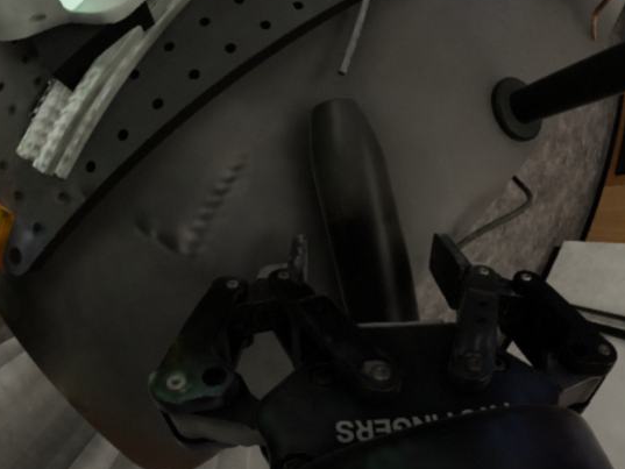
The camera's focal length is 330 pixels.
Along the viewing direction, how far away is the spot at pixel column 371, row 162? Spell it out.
One hundred fifty-two millimetres
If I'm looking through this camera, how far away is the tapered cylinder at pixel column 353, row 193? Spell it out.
One hundred fifty-one millimetres
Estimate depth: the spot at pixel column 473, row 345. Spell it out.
Seventy-nine millimetres
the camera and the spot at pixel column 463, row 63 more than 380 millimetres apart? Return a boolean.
False
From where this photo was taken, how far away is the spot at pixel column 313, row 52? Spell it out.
One hundred eighty-four millimetres
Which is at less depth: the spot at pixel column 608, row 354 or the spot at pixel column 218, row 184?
The spot at pixel column 608, row 354
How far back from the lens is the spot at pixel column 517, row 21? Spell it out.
Two hundred fourteen millimetres
